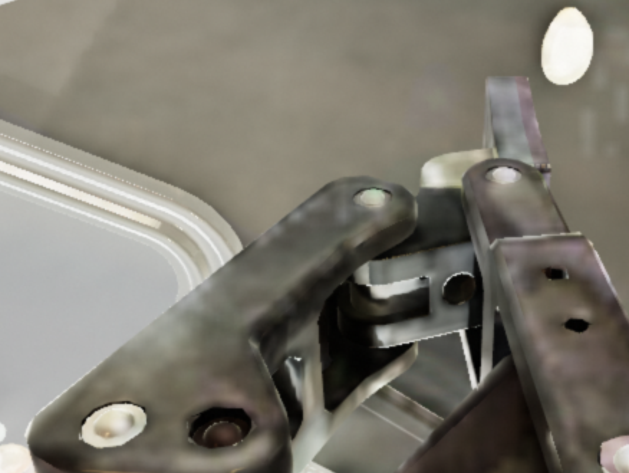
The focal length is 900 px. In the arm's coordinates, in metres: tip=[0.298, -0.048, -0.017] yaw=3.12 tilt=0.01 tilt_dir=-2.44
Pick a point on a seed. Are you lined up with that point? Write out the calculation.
Seed: pixel (567, 33)
Going straight down, the gripper lands at: (550, 46)
Gap right in the picture ≈ 0.004 m
Gap up in the picture ≈ 0.003 m
Picture right, in the arm's axes = (cos(yaw), sin(yaw)) = (cos(3.12), sin(3.12)) = (-1.000, 0.022)
Picture up, in the arm's axes = (-sin(yaw), cos(yaw)) = (-0.022, -1.000)
Move = gap right · picture right + gap up · picture up = 0.004 · (-1.000, 0.022) + 0.003 · (-0.022, -1.000) = (-0.004, -0.003) m
Goal = tip + move = (0.298, -0.048) + (-0.004, -0.003) = (0.294, -0.051) m
Distance to move = √((-0.004)² + (-0.003)²) = 0.005 m
Lined up (within 0.02 m)? 0.005 < 0.02, so yes
